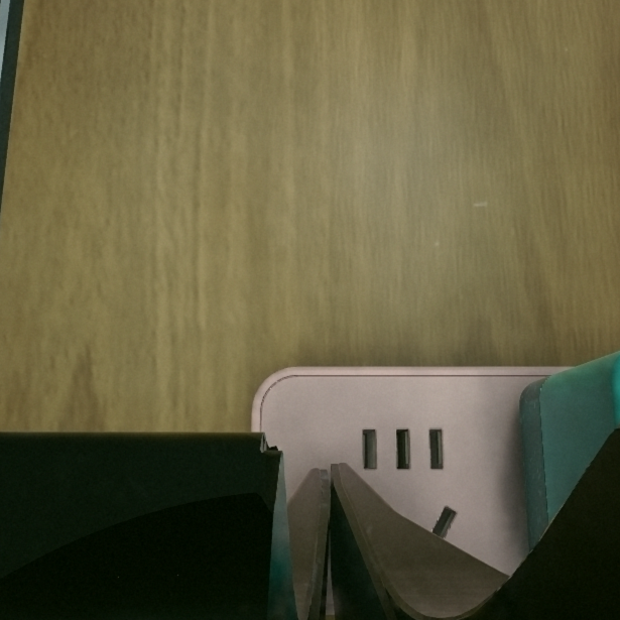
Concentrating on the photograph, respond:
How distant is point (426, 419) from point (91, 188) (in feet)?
0.324

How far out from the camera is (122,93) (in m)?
0.179

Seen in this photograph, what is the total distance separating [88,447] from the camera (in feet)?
0.061

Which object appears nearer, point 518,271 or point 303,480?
point 303,480

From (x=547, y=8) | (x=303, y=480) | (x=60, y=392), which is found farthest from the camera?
(x=547, y=8)

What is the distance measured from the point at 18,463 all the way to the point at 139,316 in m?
0.153

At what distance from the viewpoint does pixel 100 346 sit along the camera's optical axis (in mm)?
166

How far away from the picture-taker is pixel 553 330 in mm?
167

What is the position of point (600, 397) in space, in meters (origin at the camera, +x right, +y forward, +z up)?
(0.040, 0.099, -0.012)

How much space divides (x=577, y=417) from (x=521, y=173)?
0.278 feet

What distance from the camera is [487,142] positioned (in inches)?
6.95

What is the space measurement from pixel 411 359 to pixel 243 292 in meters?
0.042

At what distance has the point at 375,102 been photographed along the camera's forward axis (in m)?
0.179

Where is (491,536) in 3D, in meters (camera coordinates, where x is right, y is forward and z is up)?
(0.034, 0.132, -0.042)

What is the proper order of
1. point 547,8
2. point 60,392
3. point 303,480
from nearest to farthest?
point 303,480
point 60,392
point 547,8

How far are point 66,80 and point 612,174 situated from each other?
0.138 metres

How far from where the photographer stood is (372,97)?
7.05 inches

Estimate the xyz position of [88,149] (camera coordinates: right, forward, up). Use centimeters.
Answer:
(-5.5, 17.6, 4.0)

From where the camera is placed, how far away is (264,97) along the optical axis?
179mm

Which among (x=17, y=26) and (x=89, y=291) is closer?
(x=89, y=291)

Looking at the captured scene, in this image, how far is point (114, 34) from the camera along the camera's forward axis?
7.19 inches

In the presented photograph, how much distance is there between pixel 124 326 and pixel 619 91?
0.445ft
